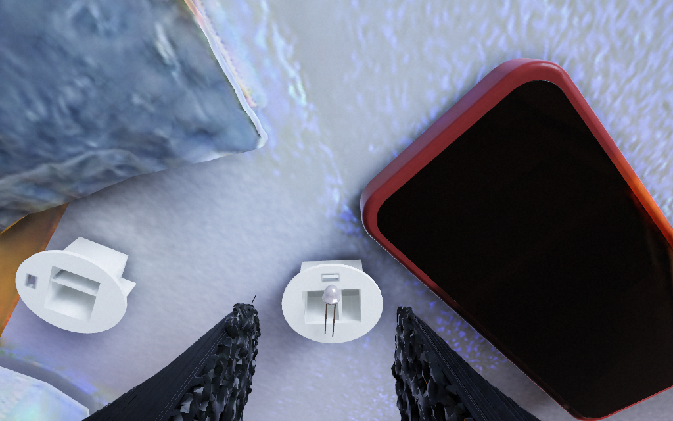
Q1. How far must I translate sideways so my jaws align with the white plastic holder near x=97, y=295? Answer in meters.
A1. Left 0.07 meters.

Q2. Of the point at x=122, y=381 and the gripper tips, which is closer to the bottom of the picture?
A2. The point at x=122, y=381 is nearer the bottom of the picture than the gripper tips.

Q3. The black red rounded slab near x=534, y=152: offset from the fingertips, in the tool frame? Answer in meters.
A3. Move the gripper 0.05 meters right, 0.04 meters up and 0.01 meters forward.

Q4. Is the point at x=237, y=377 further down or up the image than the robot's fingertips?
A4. The point at x=237, y=377 is further down in the image.

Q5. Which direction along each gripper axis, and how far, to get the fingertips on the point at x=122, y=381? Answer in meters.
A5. The fingertips will meet the point at x=122, y=381 after a gripper-frame move of 0.09 meters left, 0.06 meters down and 0.03 meters forward.

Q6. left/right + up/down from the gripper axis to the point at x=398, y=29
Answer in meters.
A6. In the gripper frame, pointing the fingers straight at the point at x=398, y=29 calls for a shift of 0.02 meters right and 0.07 meters up.

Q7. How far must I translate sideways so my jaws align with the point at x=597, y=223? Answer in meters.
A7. Right 0.08 meters.

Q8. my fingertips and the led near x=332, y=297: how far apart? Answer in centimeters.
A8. Approx. 1 centimeter.

